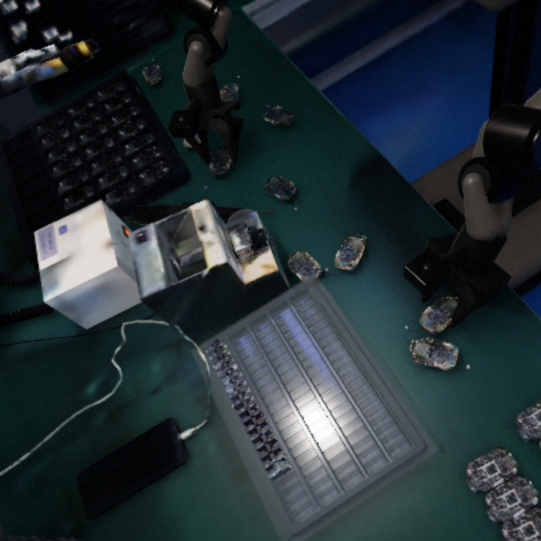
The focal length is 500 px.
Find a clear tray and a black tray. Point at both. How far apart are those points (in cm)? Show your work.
Clear tray: pixel (296, 339), depth: about 71.7 cm
Black tray: pixel (35, 200), depth: about 100.4 cm
Gap in the image plane: about 60.9 cm
Depth gap = 100.4 - 71.7 = 28.7 cm
Straight-line distance = sqrt(gap in the image plane^2 + depth gap^2) = sqrt(60.9^2 + 28.7^2) = 67.3 cm
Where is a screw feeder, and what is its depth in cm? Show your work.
Pixel: (213, 276)
Edges: (140, 295), (272, 237)
Size in the image = sqrt((272 - 140)^2 + (295 - 237)^2) = 144 px
True size: about 21.3 cm
Distance = focal length * true size / size in the image = 500 * 21.3 / 144 = 74.0 cm
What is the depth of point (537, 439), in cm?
62.6
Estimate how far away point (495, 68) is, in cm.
110.1
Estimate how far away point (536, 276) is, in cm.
143.0
